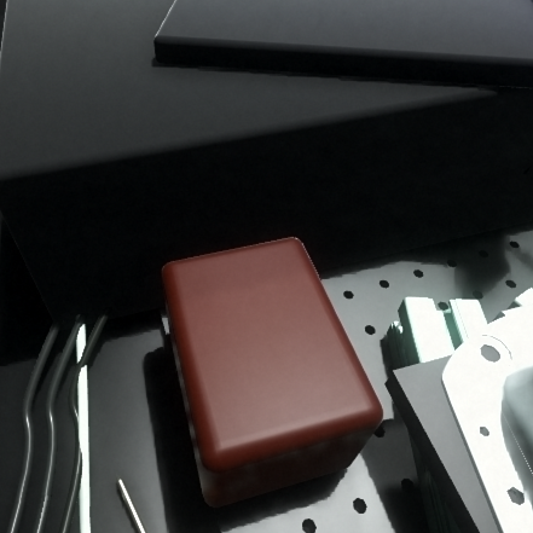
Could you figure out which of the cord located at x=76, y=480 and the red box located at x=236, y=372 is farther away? the cord
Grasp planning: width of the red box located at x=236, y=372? about 0.072 meters
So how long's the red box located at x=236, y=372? about 0.106 meters
